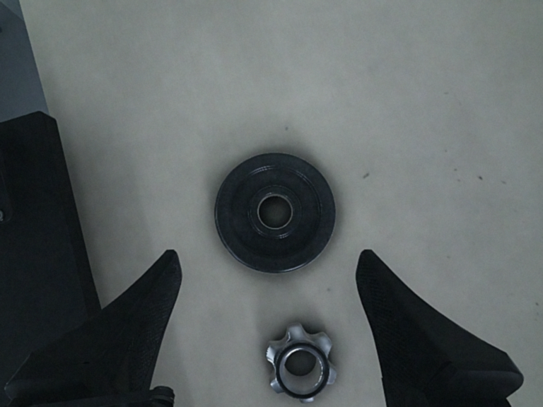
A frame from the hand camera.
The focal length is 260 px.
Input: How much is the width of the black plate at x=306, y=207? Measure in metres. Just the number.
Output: 0.090
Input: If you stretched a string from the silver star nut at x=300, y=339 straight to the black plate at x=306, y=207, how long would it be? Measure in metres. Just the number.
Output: 0.095
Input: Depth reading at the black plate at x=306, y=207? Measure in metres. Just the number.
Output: 0.194
